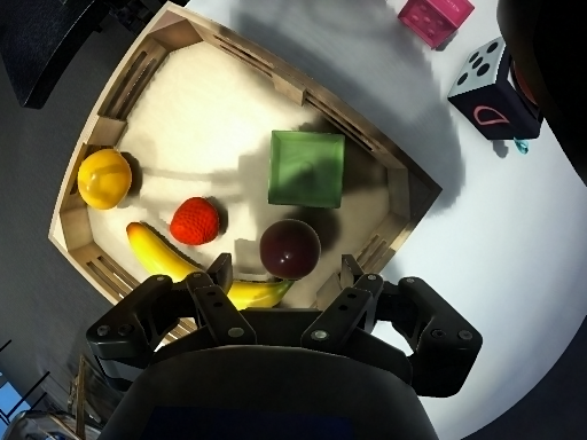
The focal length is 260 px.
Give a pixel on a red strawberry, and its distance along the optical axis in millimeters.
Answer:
(190,226), 200 millimeters

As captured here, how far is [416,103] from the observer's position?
0.22 metres

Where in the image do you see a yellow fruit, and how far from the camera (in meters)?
[104,169], 0.185 meters

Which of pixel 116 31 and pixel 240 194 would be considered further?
pixel 116 31

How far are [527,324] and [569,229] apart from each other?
18.1cm

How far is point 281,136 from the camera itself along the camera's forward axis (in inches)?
6.95

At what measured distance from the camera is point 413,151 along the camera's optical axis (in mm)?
233

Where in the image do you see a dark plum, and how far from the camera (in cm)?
(283, 257), 19.9 cm

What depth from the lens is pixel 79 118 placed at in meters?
0.90

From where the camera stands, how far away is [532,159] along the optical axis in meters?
0.23

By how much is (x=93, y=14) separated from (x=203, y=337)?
1.272ft

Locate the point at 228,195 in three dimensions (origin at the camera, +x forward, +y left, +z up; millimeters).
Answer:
(238, 62, 24)

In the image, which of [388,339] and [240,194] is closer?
[240,194]

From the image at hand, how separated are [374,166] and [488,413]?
2.041ft

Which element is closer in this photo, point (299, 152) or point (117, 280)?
point (299, 152)

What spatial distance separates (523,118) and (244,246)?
0.30 m

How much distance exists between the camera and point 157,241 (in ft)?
0.75

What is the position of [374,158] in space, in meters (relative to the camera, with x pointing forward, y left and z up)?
(0.230, -0.077, 0.058)

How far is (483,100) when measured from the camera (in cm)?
17.4

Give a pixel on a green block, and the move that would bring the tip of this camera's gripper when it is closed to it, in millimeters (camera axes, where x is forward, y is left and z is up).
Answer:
(315, 160), offset (8, -21, 72)

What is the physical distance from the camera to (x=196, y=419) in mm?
23
